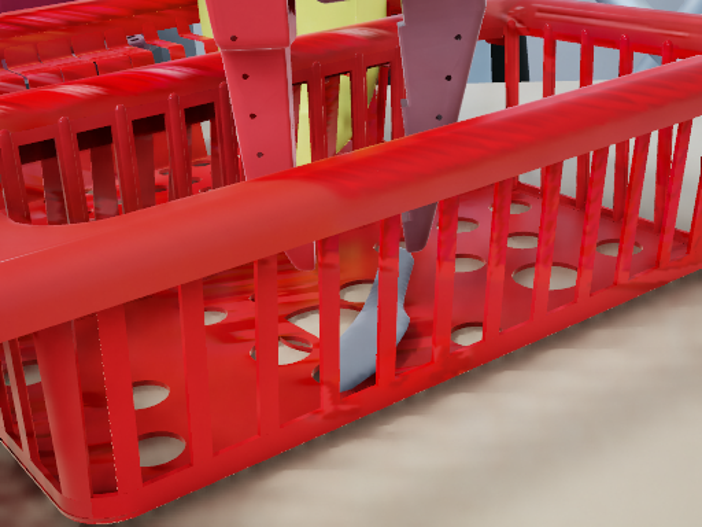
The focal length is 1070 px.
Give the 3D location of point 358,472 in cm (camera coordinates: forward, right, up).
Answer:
(22.5, 0.2, -4.4)

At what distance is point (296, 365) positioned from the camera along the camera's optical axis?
265 millimetres

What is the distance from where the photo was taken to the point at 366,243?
33.8 centimetres

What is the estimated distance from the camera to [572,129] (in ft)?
0.739

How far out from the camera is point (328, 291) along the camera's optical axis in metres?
0.221

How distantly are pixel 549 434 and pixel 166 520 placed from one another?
0.083 metres

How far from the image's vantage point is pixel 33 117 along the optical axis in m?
0.275

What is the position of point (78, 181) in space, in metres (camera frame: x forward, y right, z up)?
(0.287, -0.073, 0.022)

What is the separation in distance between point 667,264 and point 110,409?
0.162 meters

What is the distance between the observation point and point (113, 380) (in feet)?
0.648

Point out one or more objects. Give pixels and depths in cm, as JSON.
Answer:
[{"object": "red dish rack", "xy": [91, 131], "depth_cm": 29.8}]

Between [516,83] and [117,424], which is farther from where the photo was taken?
[516,83]

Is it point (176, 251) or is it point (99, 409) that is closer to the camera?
point (176, 251)

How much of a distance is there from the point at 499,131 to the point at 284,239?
55 mm

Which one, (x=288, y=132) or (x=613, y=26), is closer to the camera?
(x=288, y=132)

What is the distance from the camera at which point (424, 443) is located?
233 mm

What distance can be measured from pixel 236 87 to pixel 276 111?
0.038 ft

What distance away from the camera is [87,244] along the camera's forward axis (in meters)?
0.171
